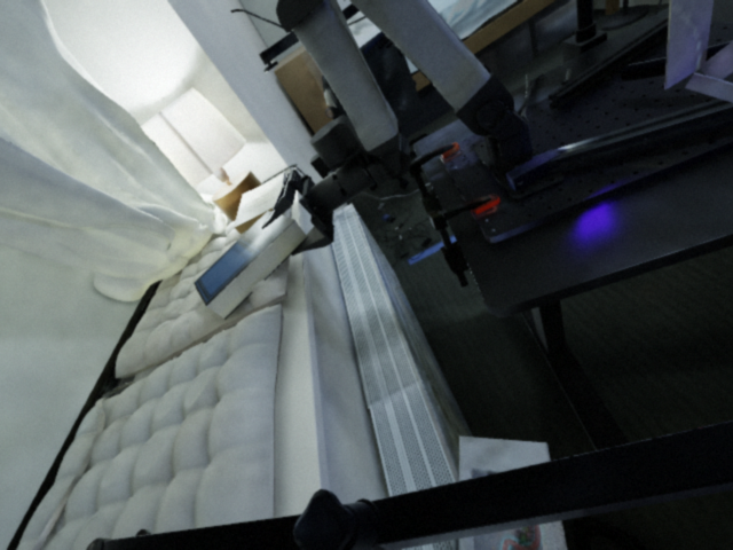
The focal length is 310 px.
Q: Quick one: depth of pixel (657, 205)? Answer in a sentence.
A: I'd say 36.6 cm.
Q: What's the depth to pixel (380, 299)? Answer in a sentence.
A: Pixel (380, 299) sits about 76.8 cm away.
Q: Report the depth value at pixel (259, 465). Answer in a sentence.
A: The depth is 34.2 cm.
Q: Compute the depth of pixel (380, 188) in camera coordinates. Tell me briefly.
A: Depth: 230.9 cm.
